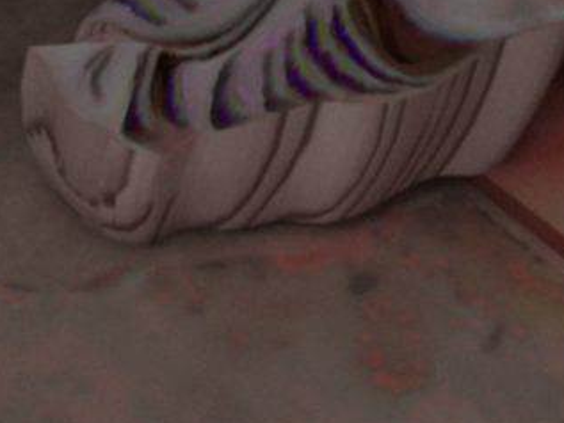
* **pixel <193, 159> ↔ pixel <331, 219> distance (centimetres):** 13.7
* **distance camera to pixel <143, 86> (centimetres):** 89.0
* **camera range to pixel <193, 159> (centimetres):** 89.5
